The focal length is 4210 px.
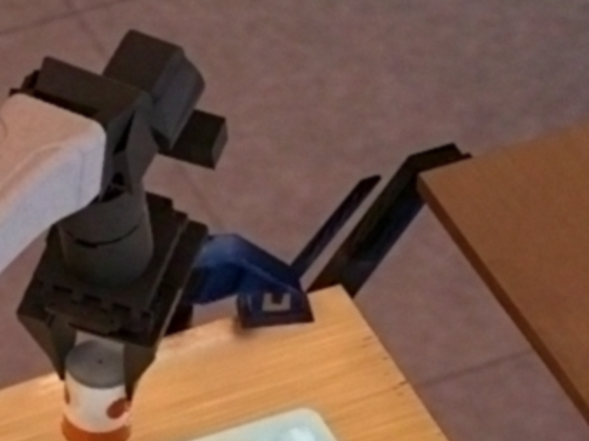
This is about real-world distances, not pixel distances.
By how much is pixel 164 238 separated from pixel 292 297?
0.721 ft

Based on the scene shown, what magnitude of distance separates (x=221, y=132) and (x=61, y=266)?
13.3cm

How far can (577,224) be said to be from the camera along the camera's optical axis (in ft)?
9.354

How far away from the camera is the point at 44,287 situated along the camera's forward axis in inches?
104.39

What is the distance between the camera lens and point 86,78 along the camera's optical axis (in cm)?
252.1

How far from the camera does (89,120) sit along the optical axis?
248.1 cm

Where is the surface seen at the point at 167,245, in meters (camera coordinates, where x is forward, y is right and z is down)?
(2.663, -0.080, 0.016)

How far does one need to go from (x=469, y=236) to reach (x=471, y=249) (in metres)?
0.010

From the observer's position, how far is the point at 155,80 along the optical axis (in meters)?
2.580

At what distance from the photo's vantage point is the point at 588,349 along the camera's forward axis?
276.4cm

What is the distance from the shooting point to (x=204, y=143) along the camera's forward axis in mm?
2663

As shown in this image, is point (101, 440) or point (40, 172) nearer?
point (40, 172)

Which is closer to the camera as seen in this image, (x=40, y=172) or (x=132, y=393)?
(x=40, y=172)

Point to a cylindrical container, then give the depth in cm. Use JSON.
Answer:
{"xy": [87, 429], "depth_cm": 272.8}

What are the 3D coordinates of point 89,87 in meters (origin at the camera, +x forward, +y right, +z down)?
(2.515, -0.123, -0.080)

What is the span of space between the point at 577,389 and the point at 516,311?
0.082 meters

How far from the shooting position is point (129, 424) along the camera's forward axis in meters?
2.747
